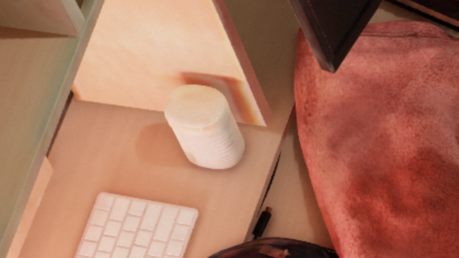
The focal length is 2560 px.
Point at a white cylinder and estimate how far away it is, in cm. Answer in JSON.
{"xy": [206, 155], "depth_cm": 268.2}
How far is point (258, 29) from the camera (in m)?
2.794
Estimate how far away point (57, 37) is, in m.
2.265
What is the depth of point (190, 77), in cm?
268.0
